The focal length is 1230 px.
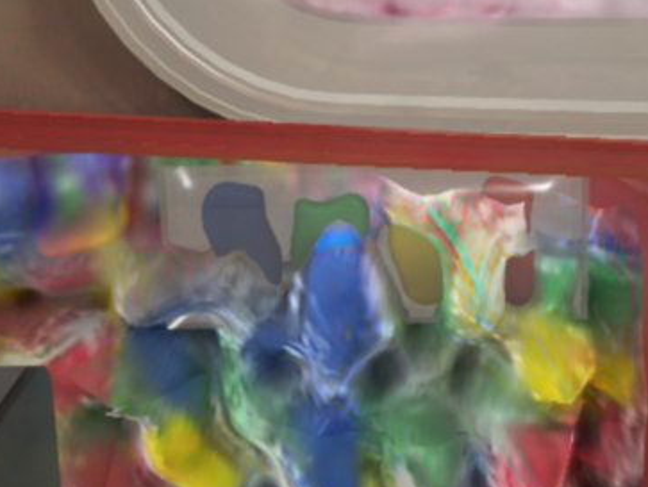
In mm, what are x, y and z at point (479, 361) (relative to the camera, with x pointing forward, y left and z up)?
(232, -29, -22)

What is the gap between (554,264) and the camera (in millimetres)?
215

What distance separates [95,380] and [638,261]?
0.327ft

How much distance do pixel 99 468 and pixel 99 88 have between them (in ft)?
0.23

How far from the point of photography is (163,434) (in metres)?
0.22

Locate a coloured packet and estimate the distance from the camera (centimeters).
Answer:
(270, 468), 23.2 centimeters

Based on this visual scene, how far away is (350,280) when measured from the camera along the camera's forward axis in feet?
0.69

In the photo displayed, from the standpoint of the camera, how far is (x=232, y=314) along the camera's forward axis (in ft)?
0.71

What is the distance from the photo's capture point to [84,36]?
229 millimetres

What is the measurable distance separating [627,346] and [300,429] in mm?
62

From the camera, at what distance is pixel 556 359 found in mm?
212

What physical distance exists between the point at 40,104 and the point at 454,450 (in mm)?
100

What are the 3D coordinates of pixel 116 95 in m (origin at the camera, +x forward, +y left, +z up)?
(0.232, 0.039, 0.028)

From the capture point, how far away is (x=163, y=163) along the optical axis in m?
0.22

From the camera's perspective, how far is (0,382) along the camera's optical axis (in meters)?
0.14
